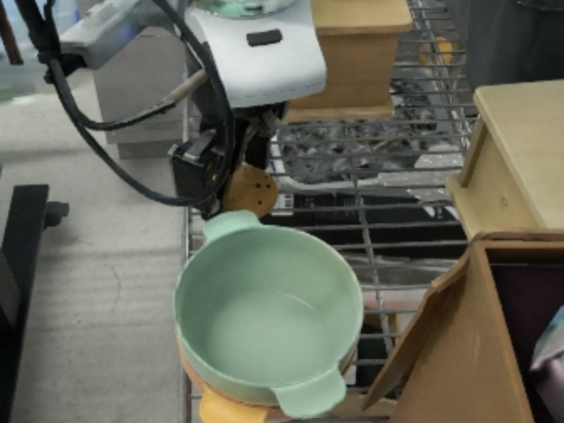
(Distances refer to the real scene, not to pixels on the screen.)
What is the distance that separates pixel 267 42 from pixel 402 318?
0.681 m

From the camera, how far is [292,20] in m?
0.409

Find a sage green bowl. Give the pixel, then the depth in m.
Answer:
(269, 331), 0.479 m

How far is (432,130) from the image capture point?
138.2cm

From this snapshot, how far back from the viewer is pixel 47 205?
1.440 metres

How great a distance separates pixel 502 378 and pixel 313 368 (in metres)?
0.195

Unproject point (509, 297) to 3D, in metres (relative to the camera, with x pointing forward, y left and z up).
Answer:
(0.305, -0.095, -0.036)

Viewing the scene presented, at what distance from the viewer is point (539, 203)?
45.8cm

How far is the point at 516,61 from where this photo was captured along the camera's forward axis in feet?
1.912

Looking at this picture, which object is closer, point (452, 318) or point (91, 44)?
point (452, 318)

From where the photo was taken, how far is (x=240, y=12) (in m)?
0.401

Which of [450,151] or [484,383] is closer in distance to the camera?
[484,383]

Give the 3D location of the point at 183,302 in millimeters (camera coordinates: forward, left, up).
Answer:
(459, 65, -60)

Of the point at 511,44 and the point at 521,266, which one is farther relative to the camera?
the point at 511,44

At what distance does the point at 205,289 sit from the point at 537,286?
0.777 feet

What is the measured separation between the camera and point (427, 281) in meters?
1.196

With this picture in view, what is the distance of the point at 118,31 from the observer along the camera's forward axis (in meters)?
0.448

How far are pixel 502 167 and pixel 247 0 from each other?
0.243 m
